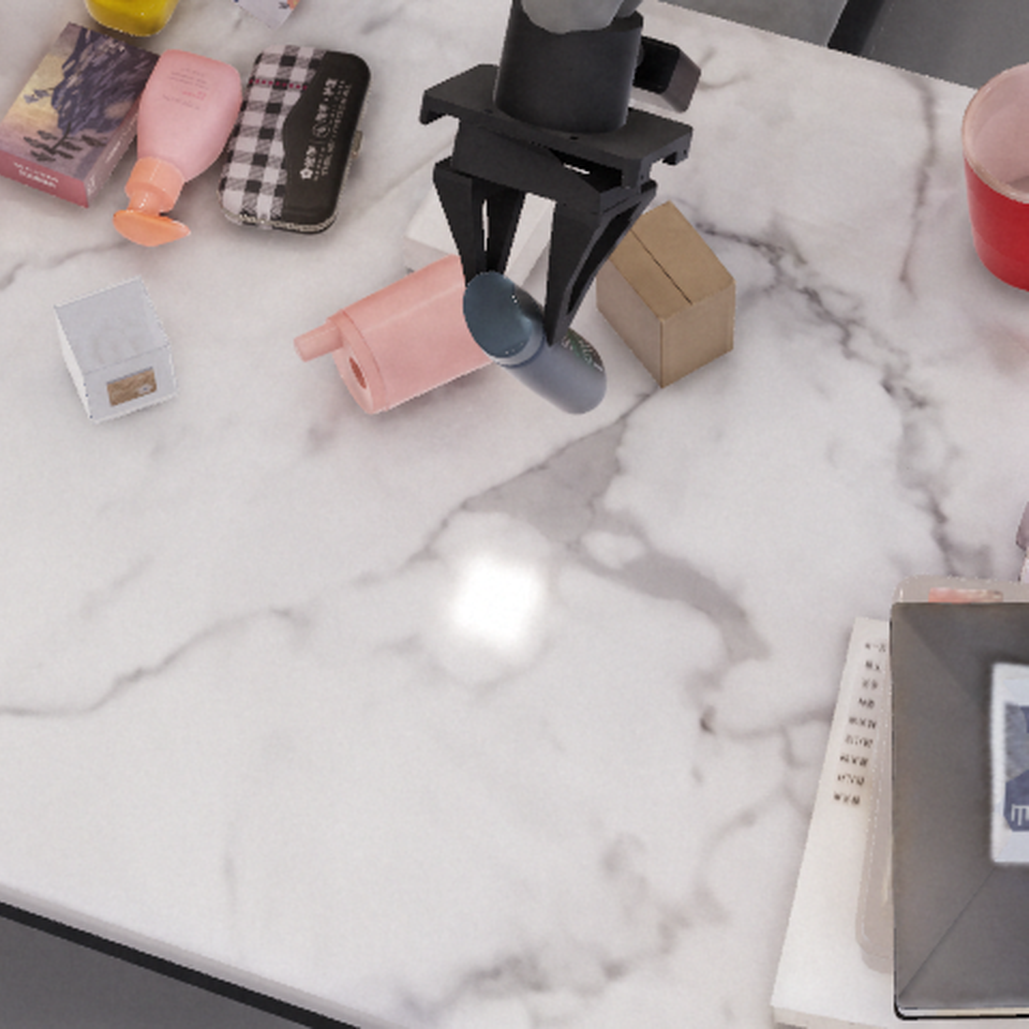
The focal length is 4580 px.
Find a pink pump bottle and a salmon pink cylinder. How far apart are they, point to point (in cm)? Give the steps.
Pink pump bottle: pixel (187, 116), depth: about 217.9 cm
Salmon pink cylinder: pixel (419, 318), depth: about 208.7 cm
Offset in the image plane: about 14.6 cm
Depth offset = 217.9 - 208.7 = 9.2 cm
Straight-line distance = sqrt(offset in the image plane^2 + depth offset^2) = sqrt(14.6^2 + 9.2^2) = 17.3 cm
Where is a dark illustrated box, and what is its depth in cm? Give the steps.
Location: (39, 129)
Edge pixels: (31, 186), (124, 41)
Span in the image = sqrt((124 - 31)^2 + (186 - 41)^2) = 172 px
Actual span: about 8.6 cm
Depth = focal length * actual span / span in the image = 4580 * 8.6 / 172 = 229.0 cm
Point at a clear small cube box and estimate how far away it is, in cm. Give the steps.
Location: (121, 359)
Edge pixels: (96, 289), (137, 409)
Span in the image = sqrt((137 - 96)^2 + (409 - 289)^2) = 127 px
Actual span: about 5.9 cm
Depth = focal length * actual span / span in the image = 4580 * 5.9 / 127 = 212.8 cm
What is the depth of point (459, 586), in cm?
207.1
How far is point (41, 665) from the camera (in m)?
2.068
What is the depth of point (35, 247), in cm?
219.2
